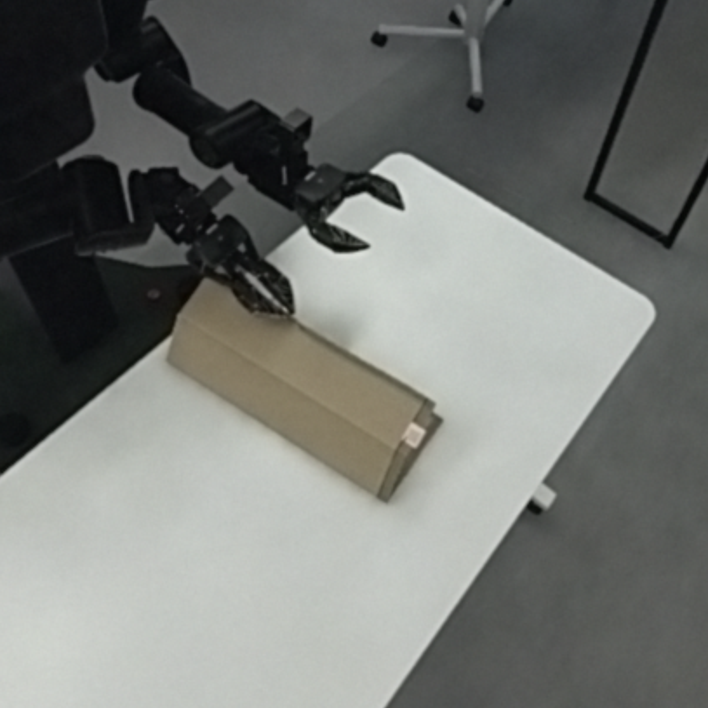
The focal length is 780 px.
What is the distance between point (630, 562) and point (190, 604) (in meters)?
1.22

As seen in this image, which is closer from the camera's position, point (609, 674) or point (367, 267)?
point (367, 267)

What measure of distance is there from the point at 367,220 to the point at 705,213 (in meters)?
1.61

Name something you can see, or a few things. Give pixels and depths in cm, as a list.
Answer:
- tan rectangular block [334,387]: 115.7 cm

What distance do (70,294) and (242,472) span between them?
714 mm

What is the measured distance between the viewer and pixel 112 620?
42.80 inches

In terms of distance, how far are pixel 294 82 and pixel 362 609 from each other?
2184mm

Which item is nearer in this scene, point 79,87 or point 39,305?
point 79,87

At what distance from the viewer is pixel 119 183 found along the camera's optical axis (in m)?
1.10

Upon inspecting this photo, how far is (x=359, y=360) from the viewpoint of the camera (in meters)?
1.16

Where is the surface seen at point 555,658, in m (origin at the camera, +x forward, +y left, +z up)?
(1.823, -0.455, -0.661)

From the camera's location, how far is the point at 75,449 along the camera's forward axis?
1.21 meters

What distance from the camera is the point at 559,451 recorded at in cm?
120.0

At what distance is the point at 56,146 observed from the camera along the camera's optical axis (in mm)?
1169

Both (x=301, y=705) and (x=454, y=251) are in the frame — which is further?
(x=454, y=251)

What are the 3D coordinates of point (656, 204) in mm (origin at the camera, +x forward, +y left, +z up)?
(2533, -1032, 507)

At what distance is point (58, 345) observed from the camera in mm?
1757

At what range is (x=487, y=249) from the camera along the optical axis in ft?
4.60
